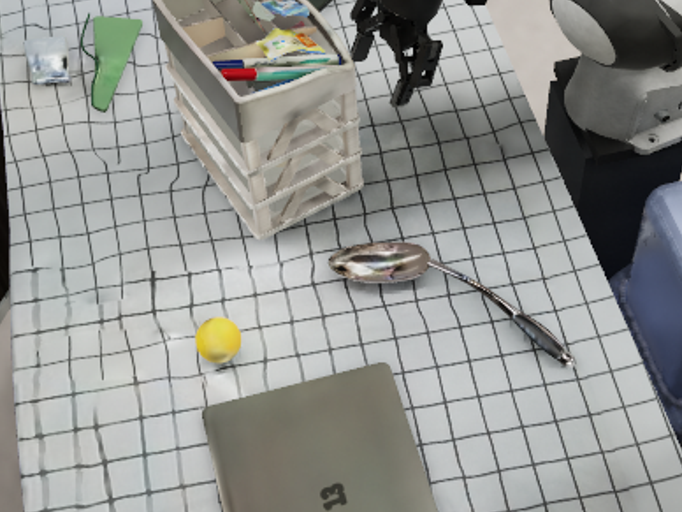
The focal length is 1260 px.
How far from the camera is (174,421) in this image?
1.420 metres

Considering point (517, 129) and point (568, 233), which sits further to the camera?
point (517, 129)

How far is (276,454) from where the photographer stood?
1375 millimetres

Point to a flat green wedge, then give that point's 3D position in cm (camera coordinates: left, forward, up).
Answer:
(111,57), at (31.9, 175.8, 27.6)

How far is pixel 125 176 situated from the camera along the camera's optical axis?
5.375 feet

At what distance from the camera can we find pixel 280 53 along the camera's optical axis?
143.2 cm

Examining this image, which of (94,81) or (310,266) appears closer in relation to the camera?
(310,266)

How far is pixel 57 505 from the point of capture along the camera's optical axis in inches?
53.78

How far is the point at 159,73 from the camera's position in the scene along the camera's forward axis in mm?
1746

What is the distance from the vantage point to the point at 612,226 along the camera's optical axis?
1.750m

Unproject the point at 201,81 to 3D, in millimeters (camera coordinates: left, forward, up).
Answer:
(161, 1452, 200)

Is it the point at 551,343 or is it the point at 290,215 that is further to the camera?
the point at 290,215

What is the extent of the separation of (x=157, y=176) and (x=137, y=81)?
0.176 m

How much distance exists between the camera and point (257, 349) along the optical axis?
1.471m

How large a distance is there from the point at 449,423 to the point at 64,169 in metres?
0.621

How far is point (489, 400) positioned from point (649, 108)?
432mm

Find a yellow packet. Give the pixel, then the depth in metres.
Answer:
[285, 44], 1.444 metres

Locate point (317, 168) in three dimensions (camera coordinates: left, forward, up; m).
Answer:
(0.029, 1.537, 0.107)

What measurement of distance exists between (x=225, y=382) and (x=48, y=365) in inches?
8.43

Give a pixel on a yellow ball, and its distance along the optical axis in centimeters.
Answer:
(220, 345), 142.7 centimeters

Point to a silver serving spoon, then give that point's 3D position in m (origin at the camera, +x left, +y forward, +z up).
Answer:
(368, 270), at (-0.033, 1.525, -0.017)
